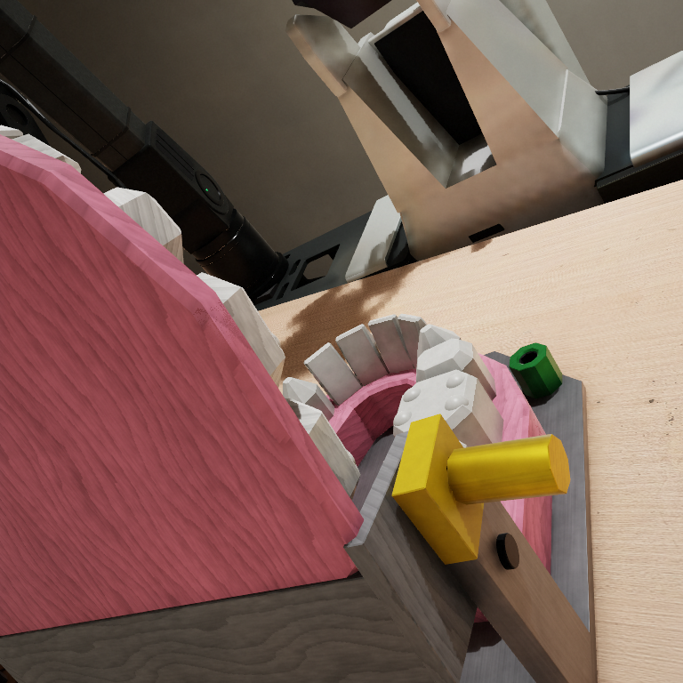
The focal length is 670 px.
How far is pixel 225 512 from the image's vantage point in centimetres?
16.9

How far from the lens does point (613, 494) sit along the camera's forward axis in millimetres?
277

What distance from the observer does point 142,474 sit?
17.2 cm

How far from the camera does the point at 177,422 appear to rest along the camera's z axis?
159 millimetres

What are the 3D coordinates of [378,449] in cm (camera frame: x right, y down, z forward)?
(2.1, 6.3, 38.8)

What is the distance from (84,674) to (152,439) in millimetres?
125

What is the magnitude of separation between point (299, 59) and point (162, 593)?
73.92 inches

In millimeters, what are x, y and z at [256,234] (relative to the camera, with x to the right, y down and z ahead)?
(-103, -130, 809)

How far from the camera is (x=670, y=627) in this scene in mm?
222

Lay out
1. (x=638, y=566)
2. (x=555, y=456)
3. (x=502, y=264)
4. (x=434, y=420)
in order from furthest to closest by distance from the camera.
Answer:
(x=502, y=264) → (x=638, y=566) → (x=434, y=420) → (x=555, y=456)

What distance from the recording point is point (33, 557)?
0.210m

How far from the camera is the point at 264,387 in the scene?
0.150m

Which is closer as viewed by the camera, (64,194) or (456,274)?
(64,194)

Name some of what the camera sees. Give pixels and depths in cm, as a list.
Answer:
- yellow peg (472, 478): 17.2 cm

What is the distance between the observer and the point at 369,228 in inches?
29.30

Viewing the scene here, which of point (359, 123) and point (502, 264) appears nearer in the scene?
point (502, 264)

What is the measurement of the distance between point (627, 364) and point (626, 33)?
4.594ft

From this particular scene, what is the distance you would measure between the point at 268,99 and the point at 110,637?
6.455ft
